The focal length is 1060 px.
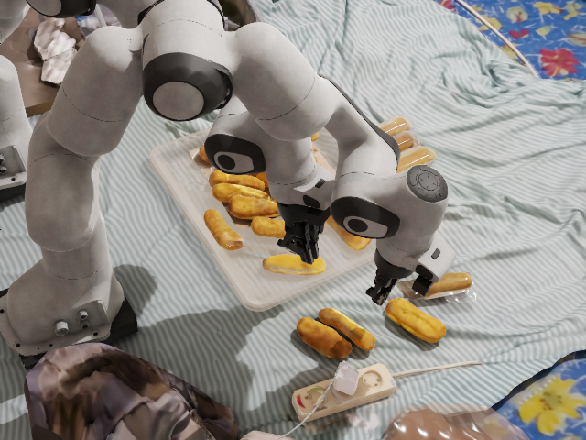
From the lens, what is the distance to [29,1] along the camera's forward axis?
1.594m

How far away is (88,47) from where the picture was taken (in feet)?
4.735

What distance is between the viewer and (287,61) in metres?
1.448

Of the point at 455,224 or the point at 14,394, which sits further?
the point at 455,224

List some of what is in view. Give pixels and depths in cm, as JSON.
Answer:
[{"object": "white plug", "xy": [345, 384], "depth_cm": 183.2}, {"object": "fried stick", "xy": [262, 225], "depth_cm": 208.5}]

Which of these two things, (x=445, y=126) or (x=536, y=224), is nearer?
(x=536, y=224)

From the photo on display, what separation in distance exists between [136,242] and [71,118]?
0.607m

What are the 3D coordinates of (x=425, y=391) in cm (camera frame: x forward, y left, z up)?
(188.6, -23.5, -30.5)

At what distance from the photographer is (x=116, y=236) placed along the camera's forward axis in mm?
2083

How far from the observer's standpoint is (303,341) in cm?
195.0

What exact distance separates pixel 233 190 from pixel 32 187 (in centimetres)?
60.7

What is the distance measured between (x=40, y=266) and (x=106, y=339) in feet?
0.624

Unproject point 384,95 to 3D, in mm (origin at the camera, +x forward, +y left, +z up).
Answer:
(2363, -203, 276)

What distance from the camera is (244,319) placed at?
197.5cm

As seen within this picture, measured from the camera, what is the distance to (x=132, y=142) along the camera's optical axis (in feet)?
7.359

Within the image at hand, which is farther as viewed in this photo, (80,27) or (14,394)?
(80,27)

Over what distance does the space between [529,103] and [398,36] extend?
0.350 meters

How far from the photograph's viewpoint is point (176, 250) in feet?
6.785
